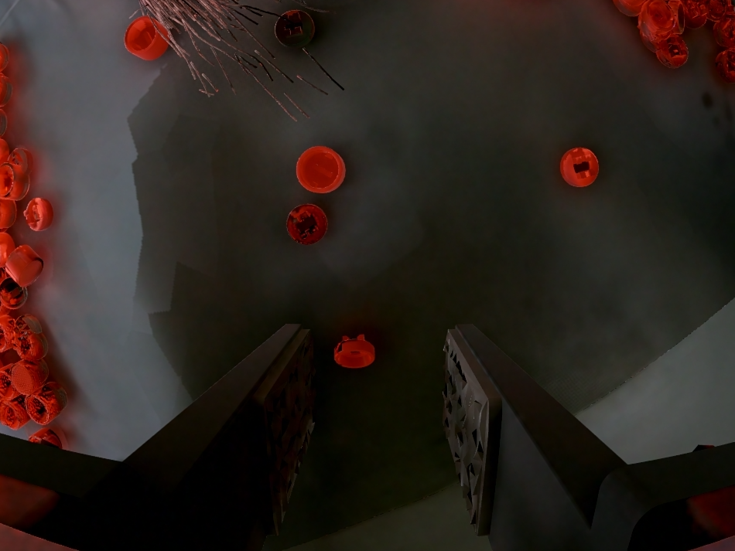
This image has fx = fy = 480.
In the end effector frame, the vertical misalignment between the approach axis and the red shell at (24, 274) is 1.7 cm up.
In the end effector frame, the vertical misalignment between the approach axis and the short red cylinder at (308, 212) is 3.9 cm up.
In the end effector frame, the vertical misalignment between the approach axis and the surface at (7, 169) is 5.9 cm up.
